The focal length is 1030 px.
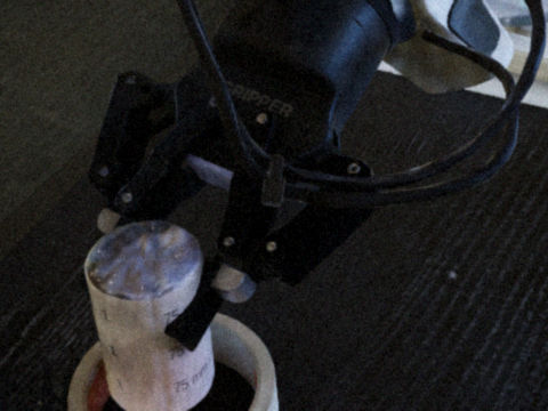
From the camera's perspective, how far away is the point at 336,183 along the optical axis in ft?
1.17

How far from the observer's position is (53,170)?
1.81 metres

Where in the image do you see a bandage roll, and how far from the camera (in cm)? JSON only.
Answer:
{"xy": [138, 363], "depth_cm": 44.0}

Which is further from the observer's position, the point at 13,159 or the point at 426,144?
the point at 13,159

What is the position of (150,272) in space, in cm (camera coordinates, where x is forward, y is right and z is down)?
(42.6, -5.1, 2.8)

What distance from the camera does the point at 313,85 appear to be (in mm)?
451

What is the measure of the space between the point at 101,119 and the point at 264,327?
1.43 metres

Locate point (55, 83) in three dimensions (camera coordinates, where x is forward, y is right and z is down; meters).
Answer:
(2.006, -0.423, -0.235)

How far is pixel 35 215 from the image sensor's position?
172.0 cm

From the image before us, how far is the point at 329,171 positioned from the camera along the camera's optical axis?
1.420ft

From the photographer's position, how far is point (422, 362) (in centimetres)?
51.5

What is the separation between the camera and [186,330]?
0.43 metres

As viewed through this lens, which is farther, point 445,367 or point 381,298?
point 381,298

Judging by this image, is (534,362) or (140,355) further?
(534,362)

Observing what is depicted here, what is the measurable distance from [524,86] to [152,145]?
1.130 ft

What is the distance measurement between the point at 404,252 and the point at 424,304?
0.131 feet

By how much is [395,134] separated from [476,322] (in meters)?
0.16

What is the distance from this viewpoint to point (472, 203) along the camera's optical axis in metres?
0.60
